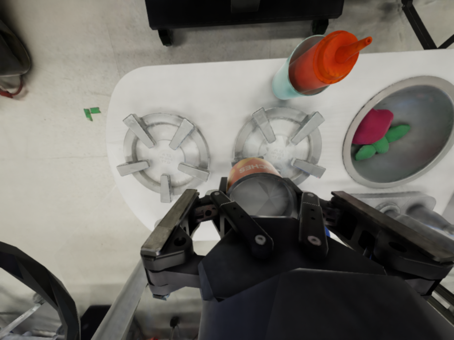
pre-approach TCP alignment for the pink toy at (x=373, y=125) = 192 mm to the right, 61 mm up.
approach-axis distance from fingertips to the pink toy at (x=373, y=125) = 82 mm.
